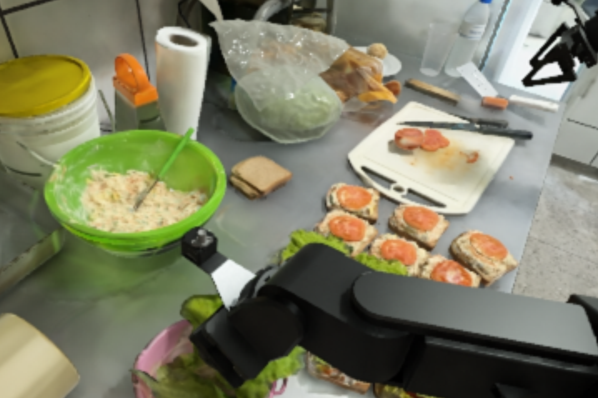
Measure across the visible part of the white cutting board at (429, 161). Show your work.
Real size ~ 27.8 cm
Opposite edges: (367, 136), (488, 185)
Apparent size = sqrt((488 - 367)**2 + (185 - 136)**2) = 131 px
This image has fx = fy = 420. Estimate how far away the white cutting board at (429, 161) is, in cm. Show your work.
Depth = focal length * real size / apparent size = 420 * 27.8 / 131 = 89.1 cm
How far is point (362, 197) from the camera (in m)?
0.795
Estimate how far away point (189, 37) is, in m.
0.749
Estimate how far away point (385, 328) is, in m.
0.273
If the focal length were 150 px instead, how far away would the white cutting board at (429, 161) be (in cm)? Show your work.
Depth = focal length * real size / apparent size = 150 * 27.8 / 131 = 31.8 cm
